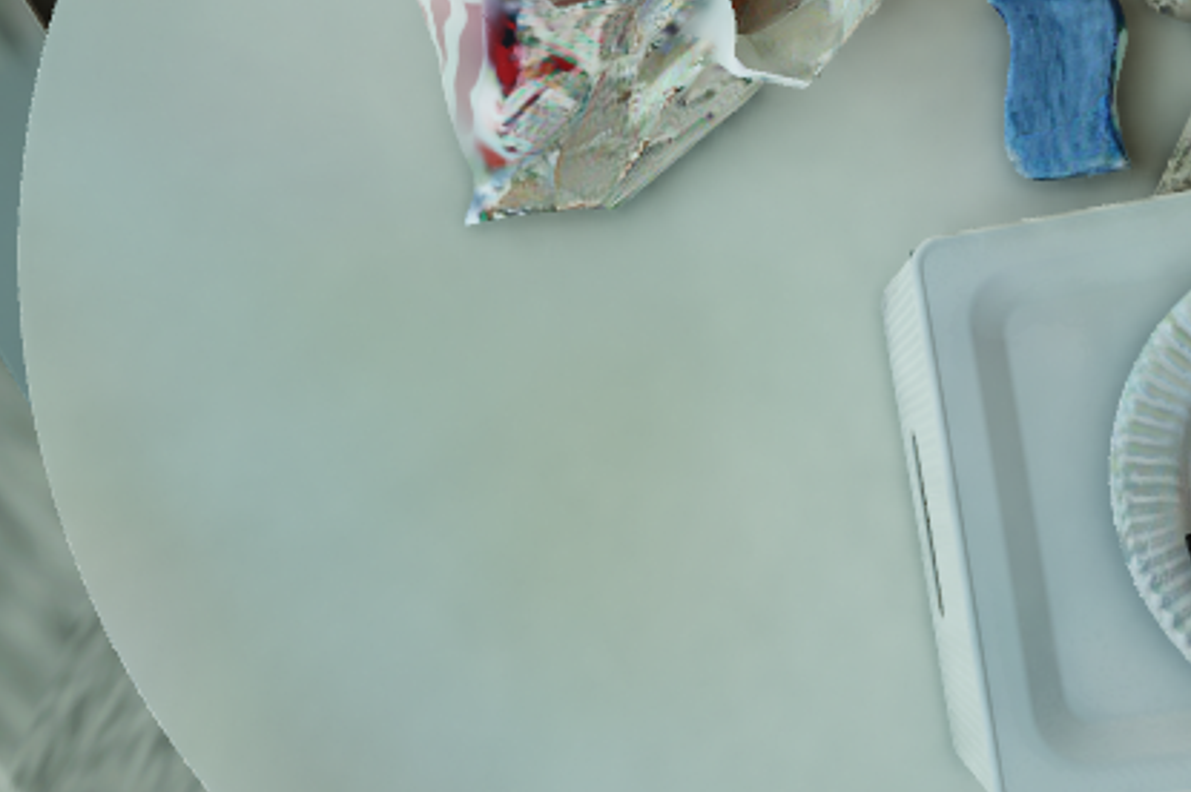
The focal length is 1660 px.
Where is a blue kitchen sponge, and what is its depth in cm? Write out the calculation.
Pixel: (1066, 41)
Opposite edges: (1007, 82), (1121, 68)
Apparent size = sqrt((1121 - 1007)^2 + (82 - 68)^2) = 115 px
Real size: about 6.2 cm
Distance from the camera = focal length * real size / apparent size = 1660 * 6.2 / 115 = 89.5 cm
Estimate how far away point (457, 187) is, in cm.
96.7
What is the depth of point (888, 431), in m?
0.92
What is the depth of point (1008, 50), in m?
0.94
